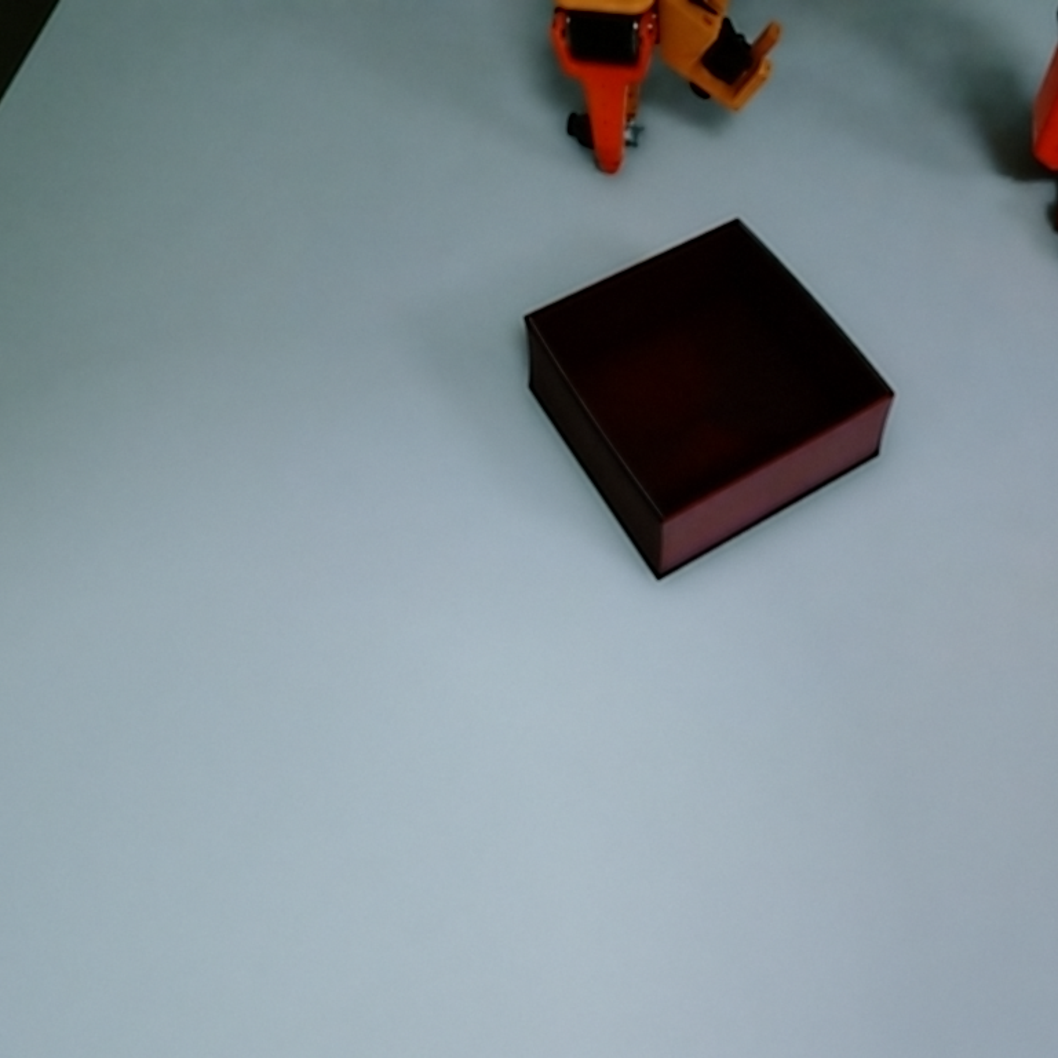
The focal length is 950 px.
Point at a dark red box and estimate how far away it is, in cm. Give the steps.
Position in the image: (682, 409)
Edges: (574, 458), (829, 313)
Apparent span = √((829 - 574)² + (458 - 313)²) = 293 px
Physical span ≈ 12.9 cm
Distance from the camera = focal length × physical span / apparent span = 950 × 12.9 / 293 = 41.8 cm
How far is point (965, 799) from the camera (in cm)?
37.0
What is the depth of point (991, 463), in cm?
43.8
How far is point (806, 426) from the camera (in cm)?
44.5
